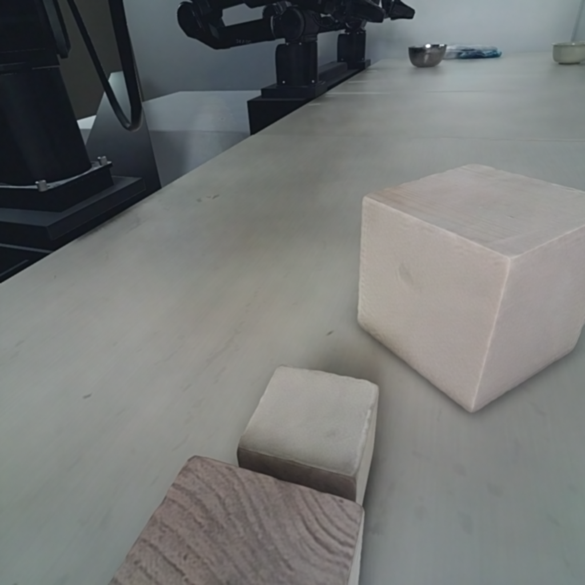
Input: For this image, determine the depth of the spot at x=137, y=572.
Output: 3.7 in.
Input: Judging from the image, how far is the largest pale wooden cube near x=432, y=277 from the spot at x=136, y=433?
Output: 5.8 in.
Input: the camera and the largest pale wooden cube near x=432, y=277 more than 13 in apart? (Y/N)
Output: N.
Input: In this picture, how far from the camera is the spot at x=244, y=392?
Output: 8.1 in.
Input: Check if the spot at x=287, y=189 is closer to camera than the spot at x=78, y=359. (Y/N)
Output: N.
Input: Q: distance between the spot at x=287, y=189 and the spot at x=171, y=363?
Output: 10.9 in.
